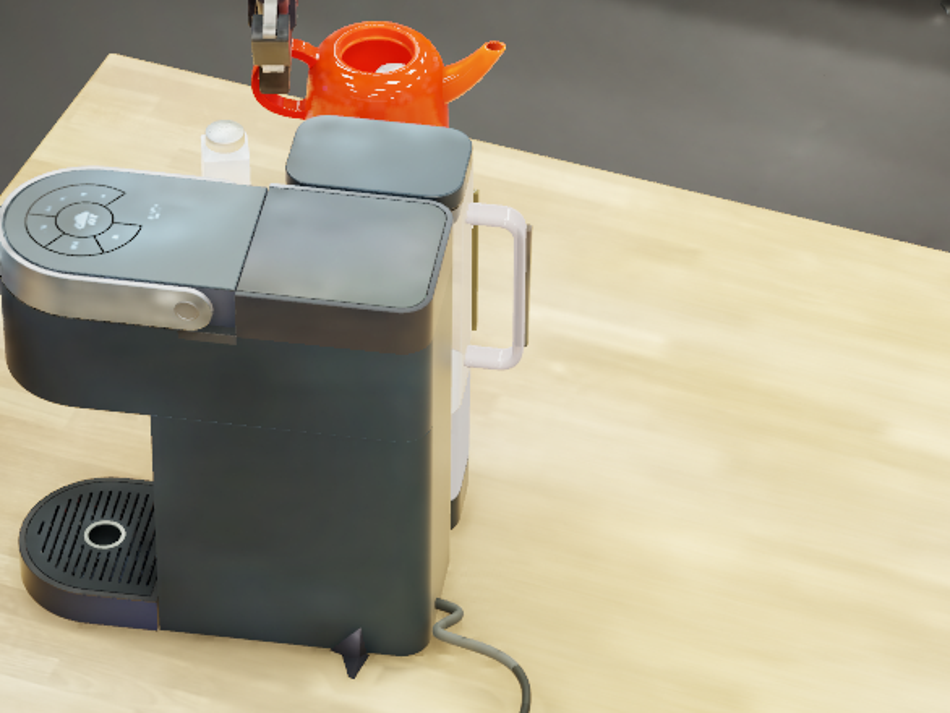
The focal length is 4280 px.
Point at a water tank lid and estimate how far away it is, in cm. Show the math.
Location: (365, 141)
Edge pixels: (291, 143), (470, 172)
Size in pixels = sqrt((470 - 291)^2 + (172 - 143)^2) = 181 px
Real size ≈ 12.2 cm
Distance = focal length * real size / size in pixels = 4280 * 12.2 / 181 = 288.5 cm
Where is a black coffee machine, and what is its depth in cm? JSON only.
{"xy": [218, 281], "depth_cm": 275.3}
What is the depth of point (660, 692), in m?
2.913
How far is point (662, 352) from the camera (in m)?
3.199
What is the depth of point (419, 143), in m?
2.884
